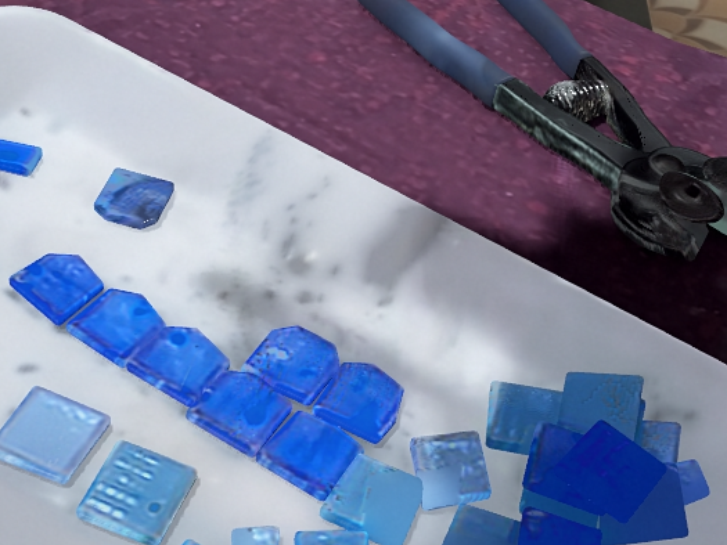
Comparing the light blue tile at (391,515) and the spot at (207,284), the more distant object is the spot at (207,284).
The light blue tile at (391,515) and the pale blue tile at (46,439) are 8.4 centimeters apart.
In camera coordinates, the pale blue tile at (46,439) has a depth of 25.6 centimeters.
